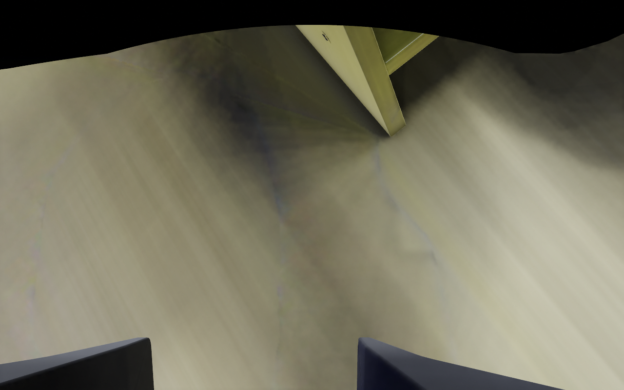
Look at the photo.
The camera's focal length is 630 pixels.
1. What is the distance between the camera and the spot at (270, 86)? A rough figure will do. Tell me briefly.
32 cm, roughly.
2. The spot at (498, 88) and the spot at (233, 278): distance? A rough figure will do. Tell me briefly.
That's roughly 15 cm.
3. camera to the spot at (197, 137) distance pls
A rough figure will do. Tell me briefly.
Its depth is about 33 cm.
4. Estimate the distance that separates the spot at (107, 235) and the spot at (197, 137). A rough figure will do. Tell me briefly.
That's roughly 7 cm.
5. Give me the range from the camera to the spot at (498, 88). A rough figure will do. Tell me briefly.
29 cm or so.
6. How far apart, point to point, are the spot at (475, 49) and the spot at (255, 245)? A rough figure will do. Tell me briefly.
14 cm or so.
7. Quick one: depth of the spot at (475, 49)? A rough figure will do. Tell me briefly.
I'd estimate 30 cm.
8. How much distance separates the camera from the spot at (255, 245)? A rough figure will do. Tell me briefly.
Somewhere near 30 cm.
